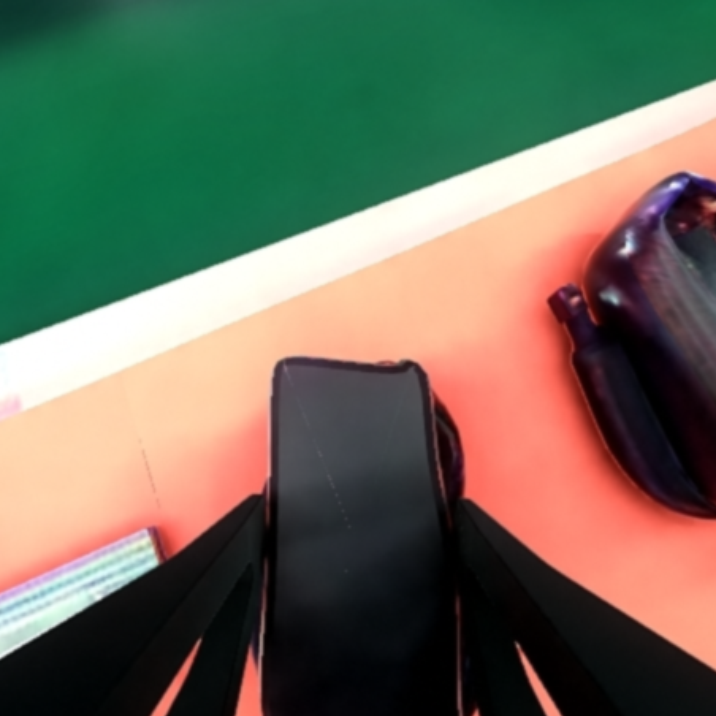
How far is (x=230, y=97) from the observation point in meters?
0.23

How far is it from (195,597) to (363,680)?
51mm

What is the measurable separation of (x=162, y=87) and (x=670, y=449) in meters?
0.27

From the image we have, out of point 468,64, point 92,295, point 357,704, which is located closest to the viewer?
point 357,704

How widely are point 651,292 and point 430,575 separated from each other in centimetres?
11.2

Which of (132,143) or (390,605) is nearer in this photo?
(390,605)

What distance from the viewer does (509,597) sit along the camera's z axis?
7.3cm

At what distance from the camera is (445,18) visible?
23.8 cm

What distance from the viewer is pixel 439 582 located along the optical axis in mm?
102

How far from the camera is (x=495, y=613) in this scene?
93mm

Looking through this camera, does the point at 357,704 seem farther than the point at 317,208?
No

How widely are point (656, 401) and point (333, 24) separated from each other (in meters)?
0.23

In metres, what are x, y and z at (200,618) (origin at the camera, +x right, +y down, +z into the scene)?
(-0.023, 0.038, 0.069)

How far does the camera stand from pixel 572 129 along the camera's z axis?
22.4 cm

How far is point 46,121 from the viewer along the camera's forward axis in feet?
0.75

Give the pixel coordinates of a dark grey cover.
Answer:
[380, 583]

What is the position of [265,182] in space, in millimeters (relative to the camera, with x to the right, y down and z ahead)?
(-44, -82, 221)

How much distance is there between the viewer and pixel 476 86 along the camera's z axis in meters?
0.23
